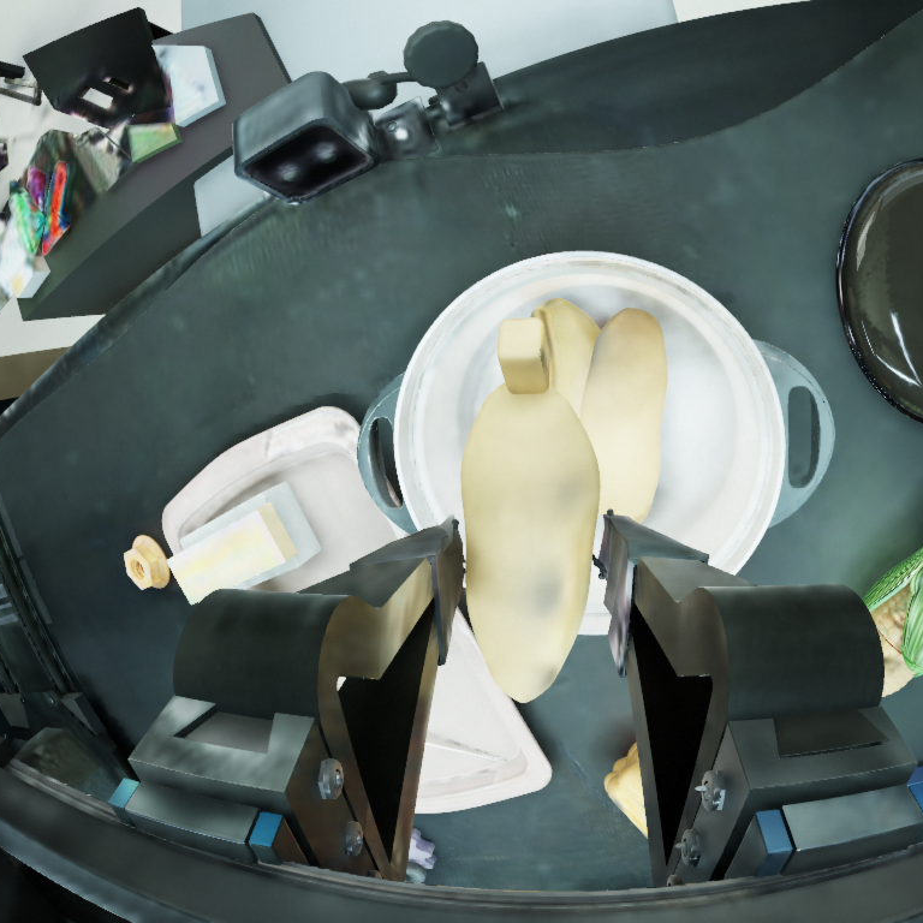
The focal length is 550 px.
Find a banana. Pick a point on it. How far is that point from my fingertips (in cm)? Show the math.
Where the fingertips would meet: at (525, 551), depth ≈ 12.9 cm
Banana: at (523, 566), depth ≈ 11.5 cm
Ahead = object depth - fingertip depth = 11.5 - 12.9 = -1.4 cm
Right of the fingertips ≈ 0.0 cm
Down from the fingertips ≈ 0.1 cm
Distance = sqrt(ahead^2 + right^2 + down^2) = sqrt((-1.4)^2 + 0.0^2 + 0.1^2) = 1.4 cm
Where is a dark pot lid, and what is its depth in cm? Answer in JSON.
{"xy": [918, 244], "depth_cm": 16.2}
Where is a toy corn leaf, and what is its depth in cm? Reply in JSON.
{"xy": [882, 593], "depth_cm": 18.6}
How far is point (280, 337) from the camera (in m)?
0.224
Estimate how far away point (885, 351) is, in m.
0.176
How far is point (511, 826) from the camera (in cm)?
27.6
